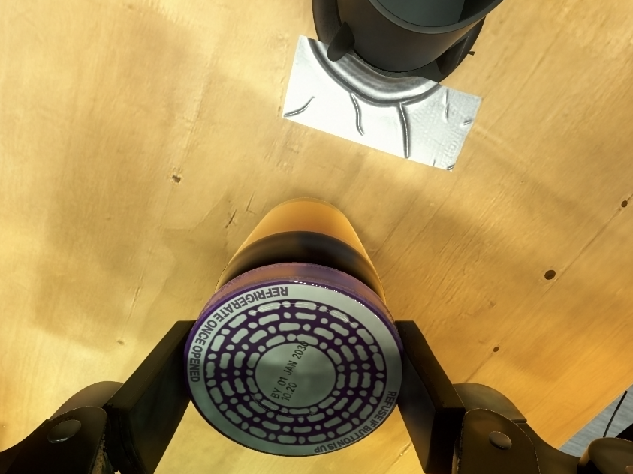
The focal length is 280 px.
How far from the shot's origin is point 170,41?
7.12 inches

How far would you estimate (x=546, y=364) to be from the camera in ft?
0.823

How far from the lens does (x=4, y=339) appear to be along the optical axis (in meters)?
0.242

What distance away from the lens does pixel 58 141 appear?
19.7cm

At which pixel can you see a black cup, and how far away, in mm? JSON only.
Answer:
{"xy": [385, 89], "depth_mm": 183}

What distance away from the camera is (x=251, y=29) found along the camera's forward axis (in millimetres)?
179

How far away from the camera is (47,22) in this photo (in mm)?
178

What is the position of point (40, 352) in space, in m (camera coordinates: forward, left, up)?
(0.246, 0.250, -0.107)

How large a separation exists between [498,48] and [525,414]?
322 mm

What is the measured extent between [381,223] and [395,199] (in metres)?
0.021

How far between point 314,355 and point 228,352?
0.96 inches

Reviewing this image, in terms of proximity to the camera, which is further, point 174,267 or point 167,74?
point 174,267

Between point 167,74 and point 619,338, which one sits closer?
point 167,74

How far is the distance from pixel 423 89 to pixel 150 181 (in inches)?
7.75

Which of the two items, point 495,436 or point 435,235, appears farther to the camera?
point 435,235

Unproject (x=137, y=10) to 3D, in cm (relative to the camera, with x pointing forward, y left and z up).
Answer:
(17.7, 10.8, 13.5)

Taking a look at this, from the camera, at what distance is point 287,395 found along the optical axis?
8.3 centimetres

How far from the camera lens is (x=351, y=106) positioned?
191mm
